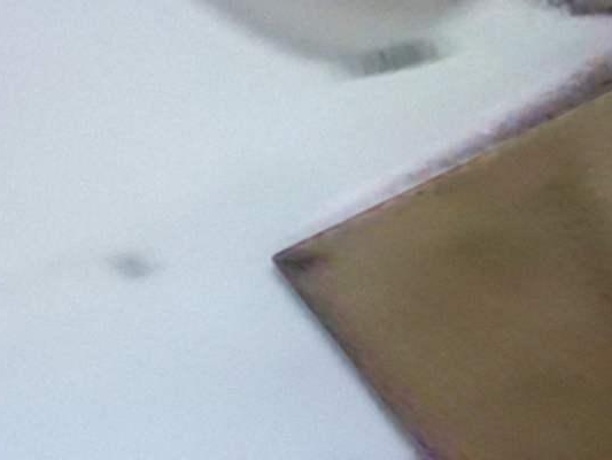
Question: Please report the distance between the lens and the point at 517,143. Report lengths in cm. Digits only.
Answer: 112.6

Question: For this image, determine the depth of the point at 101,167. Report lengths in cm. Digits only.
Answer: 112.1

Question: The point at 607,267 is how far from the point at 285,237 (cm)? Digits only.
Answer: 13.2

